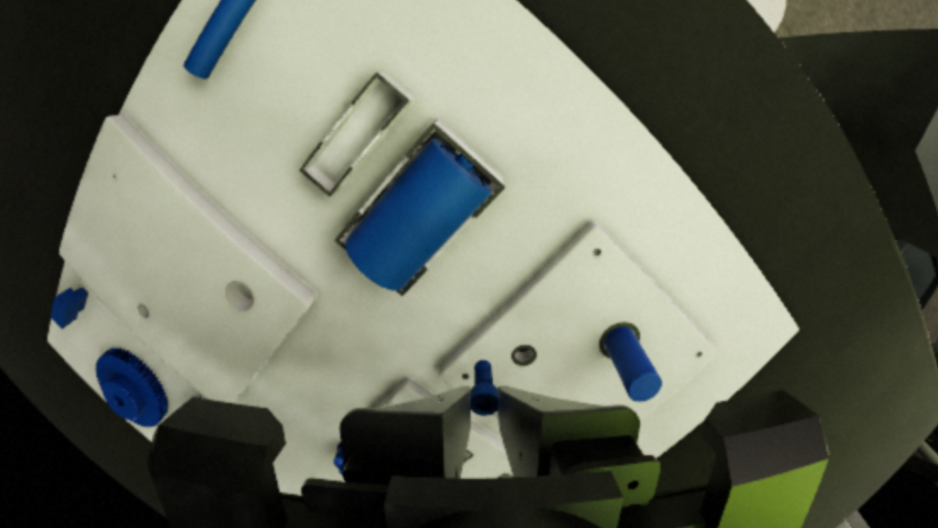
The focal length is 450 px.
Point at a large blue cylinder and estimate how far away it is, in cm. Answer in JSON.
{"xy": [446, 187], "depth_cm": 16.6}
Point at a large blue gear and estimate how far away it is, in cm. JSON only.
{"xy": [126, 381], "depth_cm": 22.4}
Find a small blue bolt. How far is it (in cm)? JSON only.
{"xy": [485, 393], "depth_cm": 17.3}
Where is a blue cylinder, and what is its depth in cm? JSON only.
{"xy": [644, 373], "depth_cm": 17.4}
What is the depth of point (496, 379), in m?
0.221
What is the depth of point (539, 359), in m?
0.217
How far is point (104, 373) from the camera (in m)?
0.228
